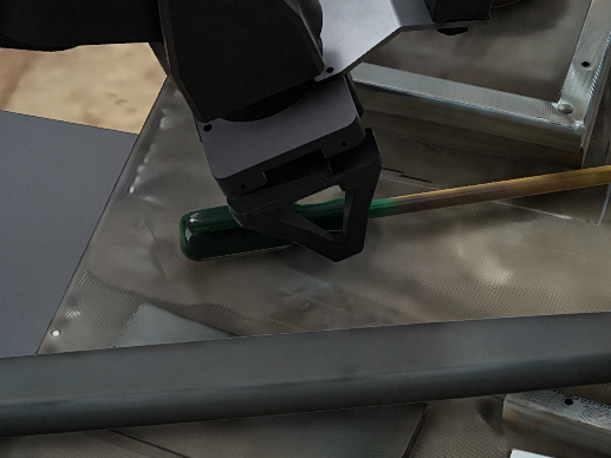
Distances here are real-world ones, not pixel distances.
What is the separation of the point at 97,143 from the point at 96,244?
35.23 inches

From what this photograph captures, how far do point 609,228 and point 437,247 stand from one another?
81 mm

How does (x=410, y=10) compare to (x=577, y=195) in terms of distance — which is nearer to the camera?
(x=410, y=10)

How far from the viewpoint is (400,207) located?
1.061m

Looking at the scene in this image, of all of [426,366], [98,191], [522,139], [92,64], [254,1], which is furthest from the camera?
[92,64]

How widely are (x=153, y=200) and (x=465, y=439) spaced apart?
0.198m

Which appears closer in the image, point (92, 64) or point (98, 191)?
point (98, 191)

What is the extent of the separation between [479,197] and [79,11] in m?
0.247

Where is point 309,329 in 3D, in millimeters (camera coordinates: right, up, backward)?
(2, -45, -1026)

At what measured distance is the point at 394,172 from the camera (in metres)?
1.094

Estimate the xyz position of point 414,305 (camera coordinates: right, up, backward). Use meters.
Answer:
(0.049, -0.034, -1.037)

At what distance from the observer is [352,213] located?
1.009 meters

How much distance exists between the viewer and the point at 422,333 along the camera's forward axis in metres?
0.980

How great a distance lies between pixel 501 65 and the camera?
114.6cm

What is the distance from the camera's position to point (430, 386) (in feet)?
3.179

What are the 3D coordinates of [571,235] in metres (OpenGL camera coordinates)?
(0.122, -0.003, -1.068)

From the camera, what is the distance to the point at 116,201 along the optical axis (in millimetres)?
1082

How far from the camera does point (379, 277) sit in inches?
41.25

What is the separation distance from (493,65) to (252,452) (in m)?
0.270

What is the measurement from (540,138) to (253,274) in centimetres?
14.9

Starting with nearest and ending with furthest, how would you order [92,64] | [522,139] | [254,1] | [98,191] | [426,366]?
[254,1]
[426,366]
[522,139]
[98,191]
[92,64]

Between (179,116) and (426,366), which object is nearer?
(426,366)

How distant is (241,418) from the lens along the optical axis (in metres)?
0.974
